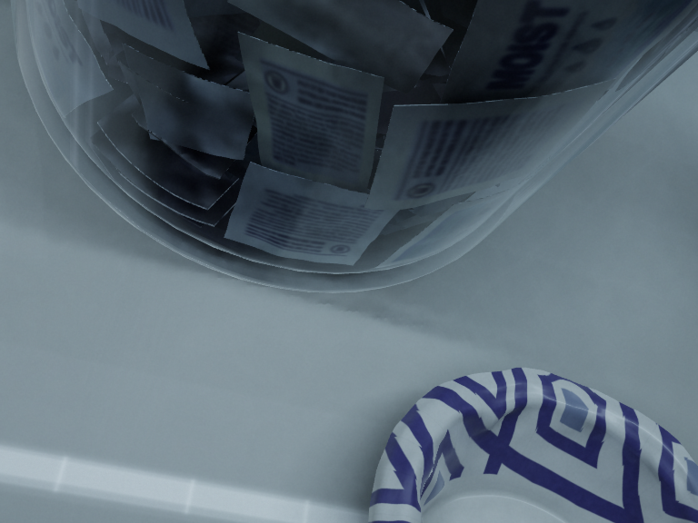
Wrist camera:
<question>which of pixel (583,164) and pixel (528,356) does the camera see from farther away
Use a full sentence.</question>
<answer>Of pixel (583,164) and pixel (528,356), the camera is farther from pixel (583,164).</answer>
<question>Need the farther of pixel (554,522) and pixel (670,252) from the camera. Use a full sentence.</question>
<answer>Of pixel (554,522) and pixel (670,252), the more remote from the camera is pixel (670,252).</answer>
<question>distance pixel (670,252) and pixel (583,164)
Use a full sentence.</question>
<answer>Pixel (670,252) and pixel (583,164) are 5.9cm apart.</answer>
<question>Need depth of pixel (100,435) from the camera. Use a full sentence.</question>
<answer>The camera sees pixel (100,435) at a depth of 20.7cm.</answer>
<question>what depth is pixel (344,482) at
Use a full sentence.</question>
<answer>From where the picture was taken, pixel (344,482) is about 22.7cm away.</answer>
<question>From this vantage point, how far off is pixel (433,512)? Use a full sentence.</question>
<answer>Relative to the camera, pixel (433,512) sits at a depth of 23.1cm.</answer>
